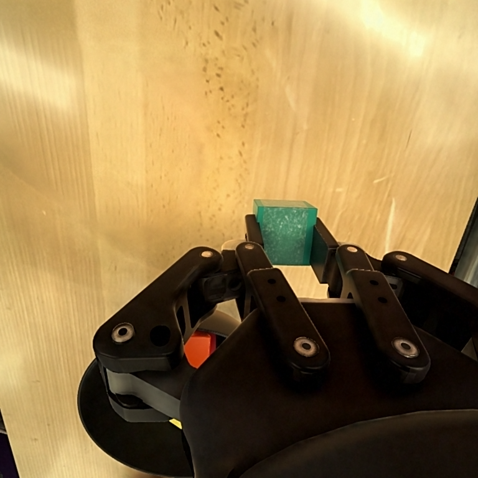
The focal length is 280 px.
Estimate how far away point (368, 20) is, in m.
0.197
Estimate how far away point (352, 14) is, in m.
0.195
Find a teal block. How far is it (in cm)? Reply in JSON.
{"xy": [294, 218], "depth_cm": 14.8}
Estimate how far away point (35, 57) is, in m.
0.197
